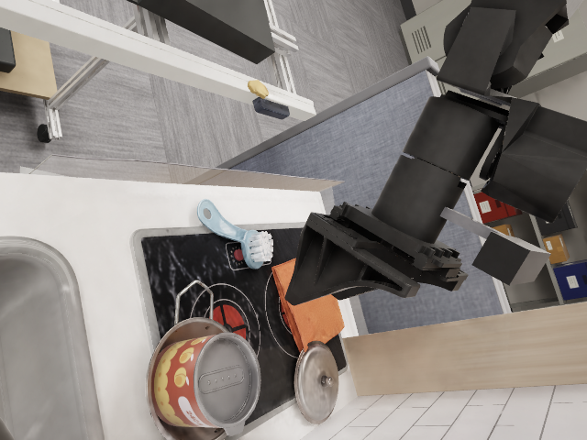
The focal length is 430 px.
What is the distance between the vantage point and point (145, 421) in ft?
1.06

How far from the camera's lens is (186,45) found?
4.900 feet

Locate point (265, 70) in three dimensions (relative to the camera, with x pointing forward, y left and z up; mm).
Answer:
(1866, 122, 648)

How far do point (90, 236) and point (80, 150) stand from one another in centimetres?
83.4

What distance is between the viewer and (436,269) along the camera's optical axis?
338 mm

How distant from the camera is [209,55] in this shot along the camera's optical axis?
1581mm

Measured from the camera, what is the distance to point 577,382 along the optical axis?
0.42 meters

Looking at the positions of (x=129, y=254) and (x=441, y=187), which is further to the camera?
(x=129, y=254)

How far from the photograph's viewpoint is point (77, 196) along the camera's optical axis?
33.0 centimetres

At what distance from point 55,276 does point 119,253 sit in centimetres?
5.6

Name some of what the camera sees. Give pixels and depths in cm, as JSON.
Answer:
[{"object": "blue brush", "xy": [259, 249], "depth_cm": 43.7}, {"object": "silver metal lid", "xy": [311, 385], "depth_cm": 46.5}]

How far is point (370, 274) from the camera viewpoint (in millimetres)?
331

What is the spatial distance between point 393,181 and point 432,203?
0.04 metres

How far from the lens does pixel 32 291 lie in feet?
1.00

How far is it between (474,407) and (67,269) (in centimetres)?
38.8

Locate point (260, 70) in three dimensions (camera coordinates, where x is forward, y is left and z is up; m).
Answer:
(1.831, 0.143, 0.636)

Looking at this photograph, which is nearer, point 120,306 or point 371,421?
point 120,306

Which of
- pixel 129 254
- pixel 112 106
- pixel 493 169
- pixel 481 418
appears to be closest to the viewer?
pixel 493 169
